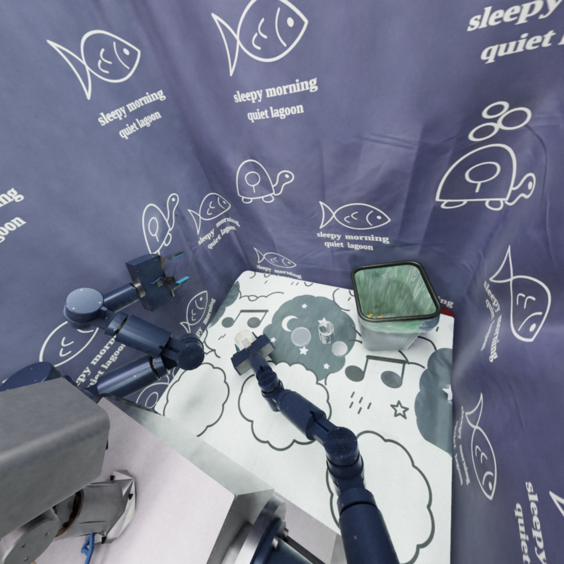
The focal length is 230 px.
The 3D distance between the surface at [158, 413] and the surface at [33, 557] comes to 0.87 m.
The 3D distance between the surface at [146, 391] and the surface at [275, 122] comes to 1.03 m.
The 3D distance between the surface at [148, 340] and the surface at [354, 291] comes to 0.60 m.
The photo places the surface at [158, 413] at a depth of 0.95 m.
